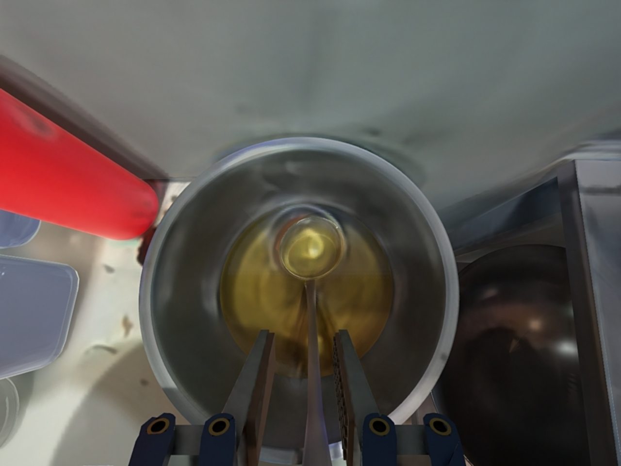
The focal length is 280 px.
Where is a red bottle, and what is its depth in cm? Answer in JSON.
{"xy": [40, 182], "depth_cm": 15.8}
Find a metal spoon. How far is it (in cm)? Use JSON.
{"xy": [312, 446], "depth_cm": 14.0}
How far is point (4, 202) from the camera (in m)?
0.155
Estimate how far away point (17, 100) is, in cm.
14.9
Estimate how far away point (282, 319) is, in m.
0.221
